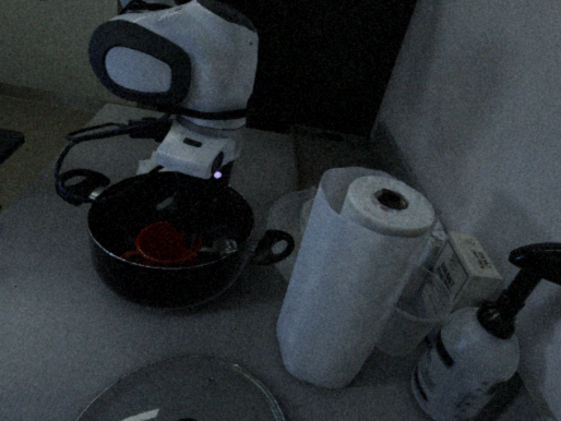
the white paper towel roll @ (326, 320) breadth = 139 mm
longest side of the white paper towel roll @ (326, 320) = 305 mm
